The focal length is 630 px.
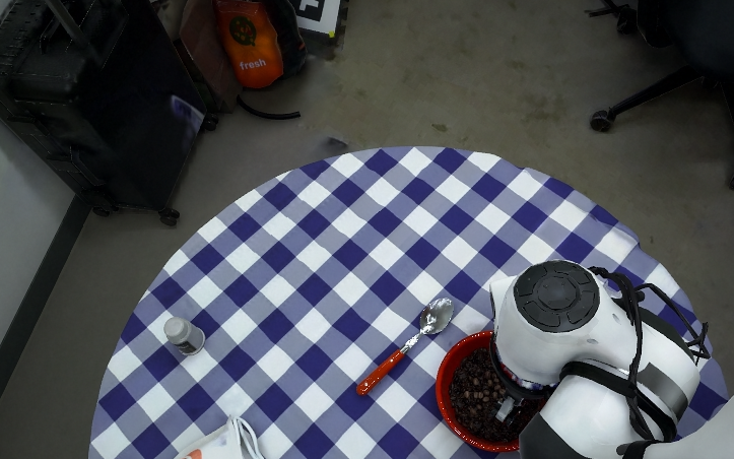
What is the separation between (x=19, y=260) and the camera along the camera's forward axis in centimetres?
177.9

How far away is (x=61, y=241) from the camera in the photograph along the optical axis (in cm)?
192.5

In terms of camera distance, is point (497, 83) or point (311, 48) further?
point (311, 48)

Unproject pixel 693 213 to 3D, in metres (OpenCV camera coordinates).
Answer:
(0.926, -0.045, 1.777)

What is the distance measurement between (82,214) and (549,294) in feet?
5.948

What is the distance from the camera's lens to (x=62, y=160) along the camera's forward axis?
1.688 metres

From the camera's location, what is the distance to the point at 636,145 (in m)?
1.906

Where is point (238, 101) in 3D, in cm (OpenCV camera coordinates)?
(-44.1, -44.0, 217.2)

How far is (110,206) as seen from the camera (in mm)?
1937

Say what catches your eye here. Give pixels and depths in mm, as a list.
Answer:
- black case (42, 65): 1488 mm
- spoon (442, 313): 952 mm
- bag (274, 55): 2027 mm
- desk chair (693, 24): 1573 mm
- red bowl (449, 361): 872 mm
- grey shaker (190, 343): 955 mm

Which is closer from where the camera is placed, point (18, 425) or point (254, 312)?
point (254, 312)

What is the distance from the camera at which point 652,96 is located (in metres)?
1.828

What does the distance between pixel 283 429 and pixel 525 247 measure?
46.1cm

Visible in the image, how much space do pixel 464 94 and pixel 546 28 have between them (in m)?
0.396

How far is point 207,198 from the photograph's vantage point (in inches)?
79.42

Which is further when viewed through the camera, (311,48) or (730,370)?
(311,48)

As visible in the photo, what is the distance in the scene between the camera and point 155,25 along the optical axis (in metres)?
1.726

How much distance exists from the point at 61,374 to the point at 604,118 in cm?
175.3
